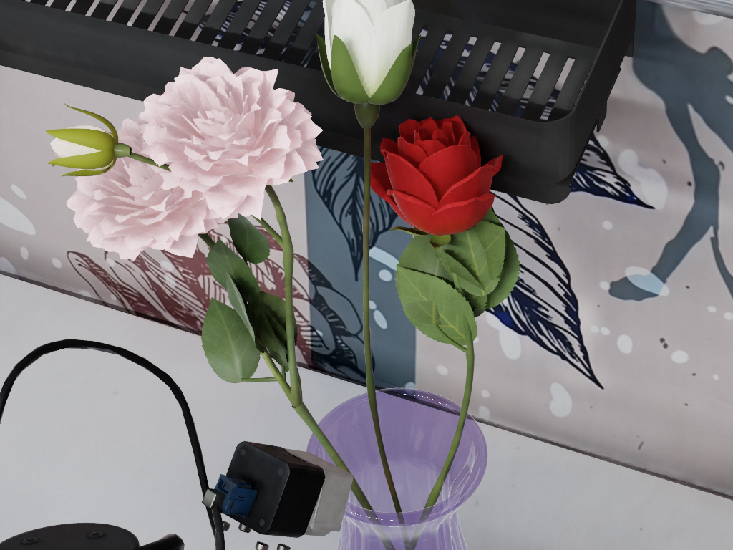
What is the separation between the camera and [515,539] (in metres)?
1.138

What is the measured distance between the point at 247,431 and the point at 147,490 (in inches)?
3.39

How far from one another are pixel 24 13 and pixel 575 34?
310 mm

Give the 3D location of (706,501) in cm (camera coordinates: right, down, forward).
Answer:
(23.1, 15.4, 115.5)

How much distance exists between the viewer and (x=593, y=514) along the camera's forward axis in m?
1.151

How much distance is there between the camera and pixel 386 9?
2.620 feet

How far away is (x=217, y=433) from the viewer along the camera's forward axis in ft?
4.016

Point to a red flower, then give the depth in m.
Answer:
[432, 179], 0.840 m

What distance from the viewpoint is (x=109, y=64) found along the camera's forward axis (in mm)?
967

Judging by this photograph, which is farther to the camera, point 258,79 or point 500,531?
point 500,531

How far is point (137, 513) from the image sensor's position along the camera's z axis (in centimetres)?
117.1

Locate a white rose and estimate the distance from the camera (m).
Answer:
[358,66], 0.803 m

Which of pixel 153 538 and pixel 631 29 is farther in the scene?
pixel 153 538

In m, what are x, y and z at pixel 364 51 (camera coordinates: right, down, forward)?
(-0.001, -0.105, 0.800)

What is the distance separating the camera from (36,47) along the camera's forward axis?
98.5 centimetres

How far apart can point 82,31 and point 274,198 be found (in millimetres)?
199

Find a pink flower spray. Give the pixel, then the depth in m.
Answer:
(132, 182), 0.822 m

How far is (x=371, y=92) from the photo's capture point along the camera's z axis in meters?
0.811

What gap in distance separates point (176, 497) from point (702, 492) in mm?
361

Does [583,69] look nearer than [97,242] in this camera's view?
No
